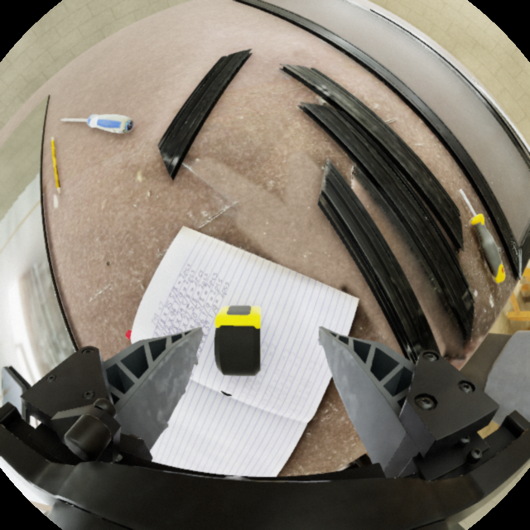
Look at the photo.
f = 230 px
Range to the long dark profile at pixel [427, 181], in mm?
Its depth is about 250 millimeters.
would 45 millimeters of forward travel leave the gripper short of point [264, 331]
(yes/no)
yes
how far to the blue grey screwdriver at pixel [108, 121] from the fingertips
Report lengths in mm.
380 millimeters.
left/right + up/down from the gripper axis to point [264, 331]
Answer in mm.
To line the gripper up with point [264, 331] in its own frame, it should move 2 millimeters right and 38 millimeters down.
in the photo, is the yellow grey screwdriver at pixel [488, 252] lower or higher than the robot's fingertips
In the photo, the yellow grey screwdriver at pixel [488, 252] appears higher than the robot's fingertips.
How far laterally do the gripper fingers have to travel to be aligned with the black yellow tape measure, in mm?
Should be 17 millimeters left.
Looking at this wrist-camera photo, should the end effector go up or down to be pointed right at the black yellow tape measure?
It's down.
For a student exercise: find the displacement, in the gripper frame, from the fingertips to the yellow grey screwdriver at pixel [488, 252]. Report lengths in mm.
340 millimeters right, 43 millimeters up and 118 millimeters forward, relative to the hand.
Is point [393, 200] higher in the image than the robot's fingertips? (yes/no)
Yes.
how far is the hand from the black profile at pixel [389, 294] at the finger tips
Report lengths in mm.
Something like 177 millimeters.
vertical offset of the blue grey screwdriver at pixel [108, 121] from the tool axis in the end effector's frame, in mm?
The gripper's vertical error to the blue grey screwdriver at pixel [108, 121], expressed in its own frame, is 241 millimeters up.
